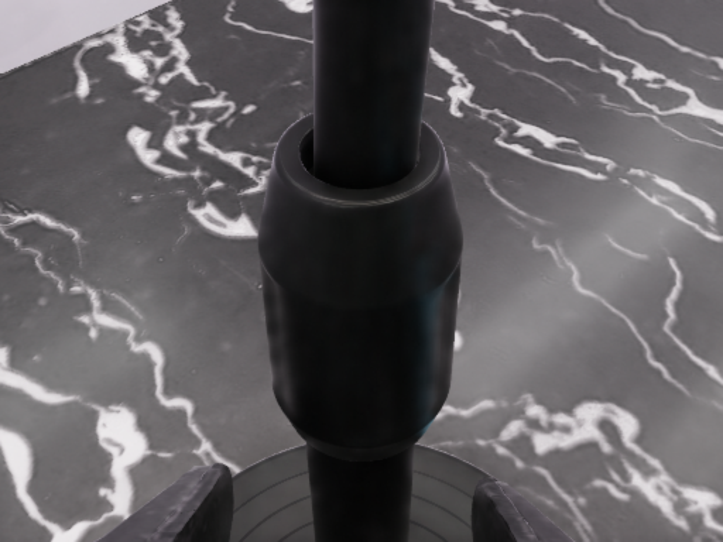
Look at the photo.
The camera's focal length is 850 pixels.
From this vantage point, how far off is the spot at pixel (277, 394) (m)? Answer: Close to 0.115 m.
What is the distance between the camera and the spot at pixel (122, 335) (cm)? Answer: Somewhere near 26.5 cm.
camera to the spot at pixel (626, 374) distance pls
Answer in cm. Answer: That's 25.7 cm.
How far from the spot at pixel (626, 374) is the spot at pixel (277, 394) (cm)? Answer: roughly 16.9 cm
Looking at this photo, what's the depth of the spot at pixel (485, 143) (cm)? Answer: 33.0 cm or so.
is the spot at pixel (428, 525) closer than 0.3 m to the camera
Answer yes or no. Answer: yes
